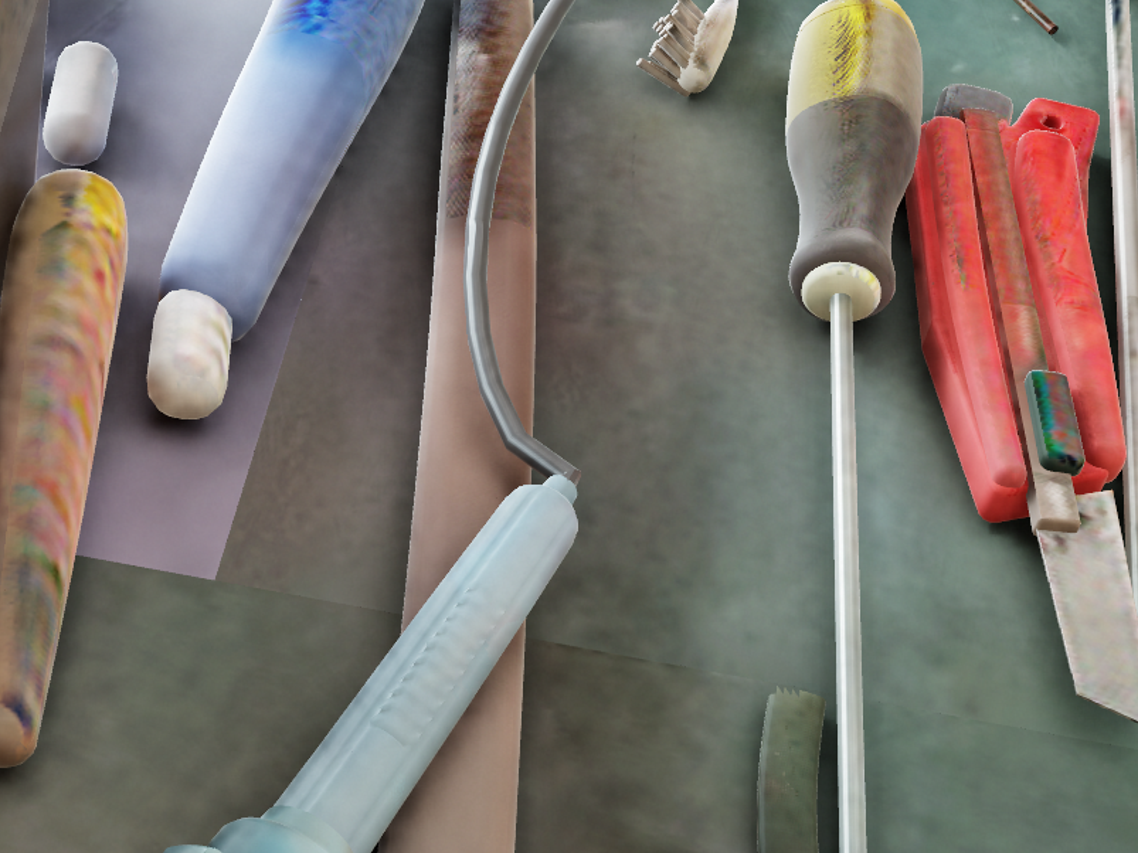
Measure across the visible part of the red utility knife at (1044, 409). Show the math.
Physical span ≈ 3.6 cm
Edge pixels: (946, 419), (1119, 402)
Apparent span = √((1119 - 946)² + (419 - 402)²) = 174 px
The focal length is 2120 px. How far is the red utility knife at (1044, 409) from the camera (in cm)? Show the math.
Depth = focal length × physical span / apparent span = 2120 × 3.6 / 174 = 43.9 cm
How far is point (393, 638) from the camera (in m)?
0.418
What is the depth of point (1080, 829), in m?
0.398
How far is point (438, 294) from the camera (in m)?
0.466
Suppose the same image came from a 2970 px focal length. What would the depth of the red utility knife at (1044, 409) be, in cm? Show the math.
Depth = focal length × physical span / apparent span = 2970 × 3.6 / 174 = 61.4 cm
